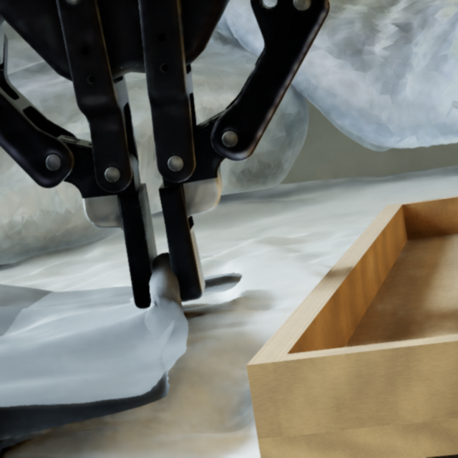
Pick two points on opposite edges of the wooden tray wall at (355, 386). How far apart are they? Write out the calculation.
Real span ≈ 1.8 cm
Edges: (351, 346), (361, 428)
Apparent span = sqrt((361 - 351)^2 + (428 - 346)^2) = 83 px
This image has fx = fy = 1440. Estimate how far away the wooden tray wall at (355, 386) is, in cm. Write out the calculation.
Depth = focal length * real span / apparent span = 1440 * 1.8 / 83 = 31.2 cm
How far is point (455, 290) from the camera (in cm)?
49.9
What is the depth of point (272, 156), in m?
1.406
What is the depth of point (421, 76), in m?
1.322
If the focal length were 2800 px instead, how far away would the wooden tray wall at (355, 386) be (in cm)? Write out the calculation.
Depth = focal length * real span / apparent span = 2800 * 1.8 / 83 = 60.7 cm
